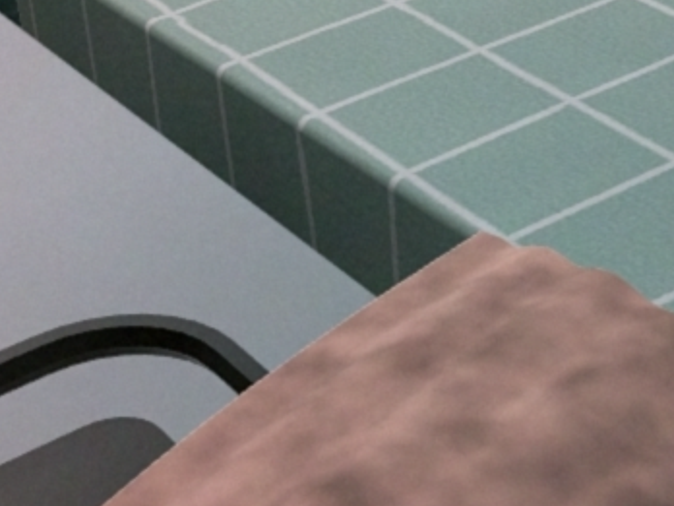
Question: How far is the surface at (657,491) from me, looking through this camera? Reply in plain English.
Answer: The depth is 7.5 inches.

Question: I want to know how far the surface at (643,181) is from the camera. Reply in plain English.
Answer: Depth: 15.6 inches.

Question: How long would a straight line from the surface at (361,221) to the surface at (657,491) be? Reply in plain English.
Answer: Estimated: 9.7 inches.

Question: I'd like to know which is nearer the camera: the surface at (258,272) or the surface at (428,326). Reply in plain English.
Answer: The surface at (428,326), it seems.

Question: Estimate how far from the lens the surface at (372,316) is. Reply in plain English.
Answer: Close to 9.0 inches.

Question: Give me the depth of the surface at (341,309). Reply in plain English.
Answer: Maybe 14.9 inches.

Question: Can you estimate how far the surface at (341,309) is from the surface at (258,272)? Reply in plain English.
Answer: Roughly 1.0 inches in a straight line.

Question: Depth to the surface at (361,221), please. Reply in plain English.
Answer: The surface at (361,221) sits about 17.0 inches away.

